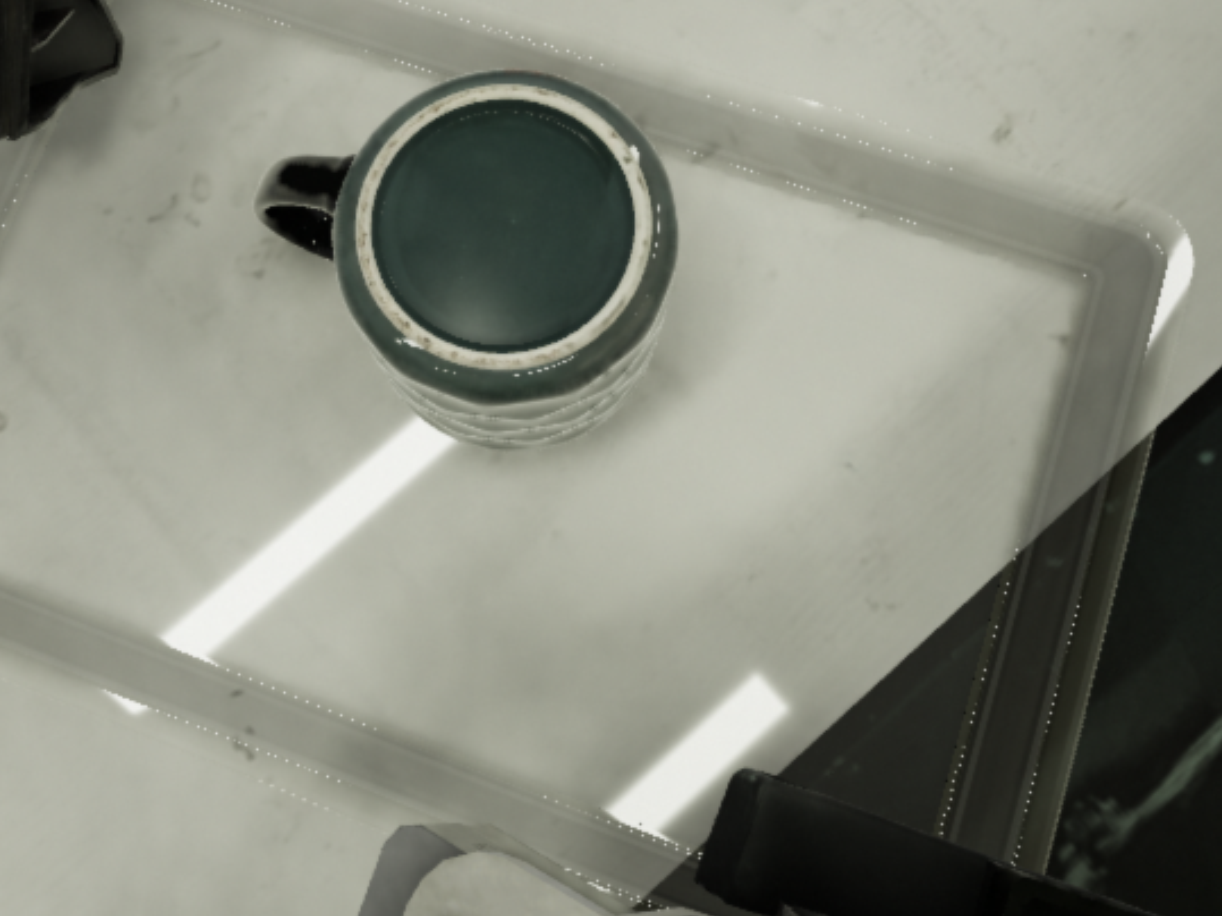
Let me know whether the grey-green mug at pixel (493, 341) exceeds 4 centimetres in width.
yep

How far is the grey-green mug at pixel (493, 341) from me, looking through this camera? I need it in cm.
24.5

